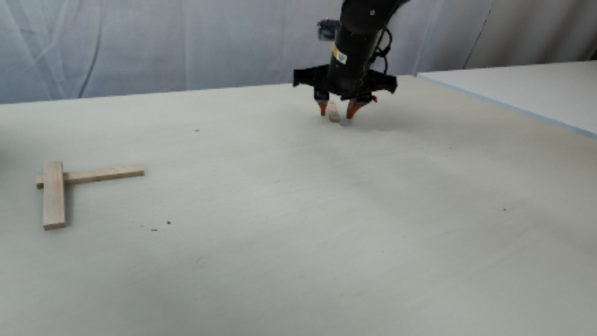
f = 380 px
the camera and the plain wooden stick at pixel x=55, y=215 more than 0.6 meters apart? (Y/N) N.
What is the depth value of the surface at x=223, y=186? 0.443 meters.
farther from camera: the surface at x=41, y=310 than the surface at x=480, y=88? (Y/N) N.
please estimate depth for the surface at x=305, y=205 0.429 meters.
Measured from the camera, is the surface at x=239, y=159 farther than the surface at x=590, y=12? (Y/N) N.
